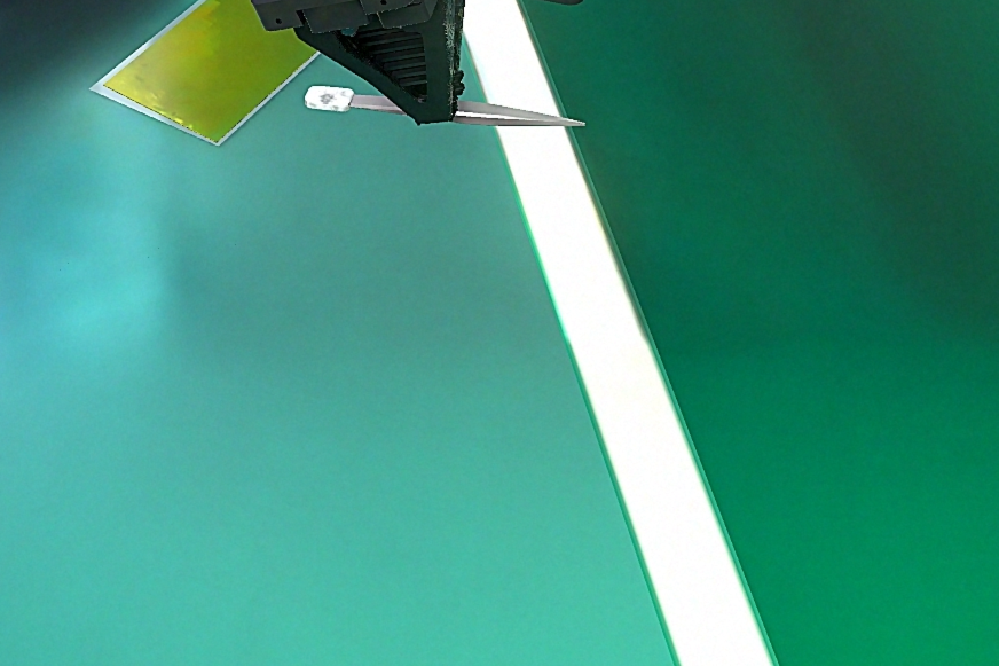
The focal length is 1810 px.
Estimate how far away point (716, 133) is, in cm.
89.1
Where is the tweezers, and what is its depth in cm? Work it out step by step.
Pixel: (490, 116)
Endpoints: (457, 111), (584, 124)
Size in the image = sqrt((584 - 457)**2 + (124 - 111)**2) = 128 px
Physical size ~ 5.4 cm
Distance = focal length * physical size / size in the image = 1810 * 5.4 / 128 = 76.4 cm
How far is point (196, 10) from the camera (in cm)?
94.7
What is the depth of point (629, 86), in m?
0.92
